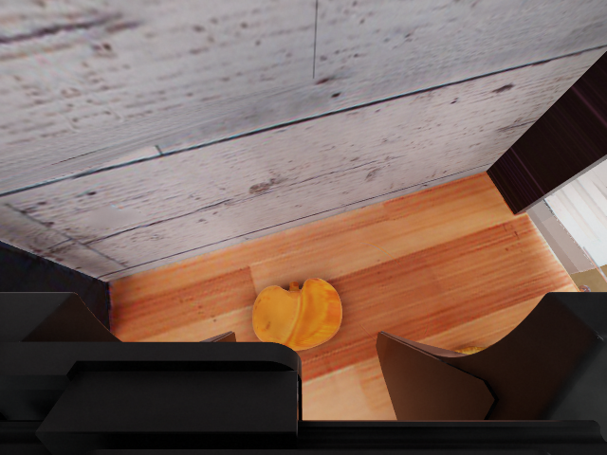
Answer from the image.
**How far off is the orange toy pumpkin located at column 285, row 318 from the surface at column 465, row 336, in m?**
0.131 m

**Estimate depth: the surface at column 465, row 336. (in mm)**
216 mm

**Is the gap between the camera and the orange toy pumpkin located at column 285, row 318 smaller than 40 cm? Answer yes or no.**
Yes

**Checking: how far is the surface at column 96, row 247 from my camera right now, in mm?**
180 mm

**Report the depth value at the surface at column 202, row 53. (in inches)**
3.8 in

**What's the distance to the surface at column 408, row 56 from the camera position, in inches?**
4.8 in

